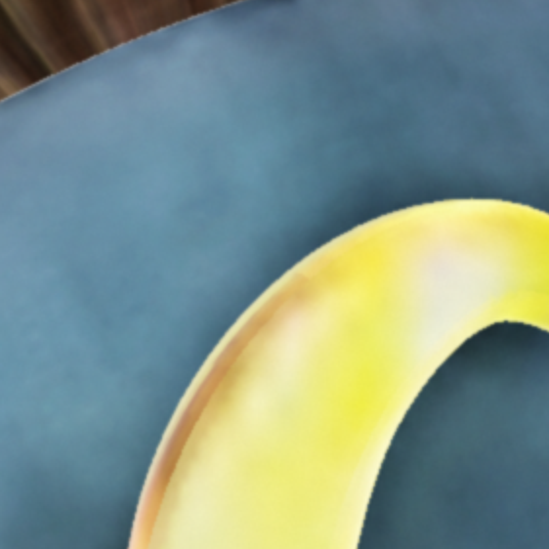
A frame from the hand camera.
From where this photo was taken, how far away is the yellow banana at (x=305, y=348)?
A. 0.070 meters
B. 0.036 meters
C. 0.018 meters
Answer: A. 0.070 meters
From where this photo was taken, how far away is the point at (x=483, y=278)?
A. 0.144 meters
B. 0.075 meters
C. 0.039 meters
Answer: B. 0.075 meters
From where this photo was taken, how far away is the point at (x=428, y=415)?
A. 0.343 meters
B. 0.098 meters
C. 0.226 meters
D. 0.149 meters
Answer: B. 0.098 meters
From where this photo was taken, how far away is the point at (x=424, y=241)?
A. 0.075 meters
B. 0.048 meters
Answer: A. 0.075 meters
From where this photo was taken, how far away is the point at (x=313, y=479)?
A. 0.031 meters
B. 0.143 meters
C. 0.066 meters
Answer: C. 0.066 meters
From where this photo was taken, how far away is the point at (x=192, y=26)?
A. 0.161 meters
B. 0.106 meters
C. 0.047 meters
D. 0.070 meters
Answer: B. 0.106 meters
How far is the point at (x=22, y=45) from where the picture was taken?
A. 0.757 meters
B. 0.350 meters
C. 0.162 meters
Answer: B. 0.350 meters
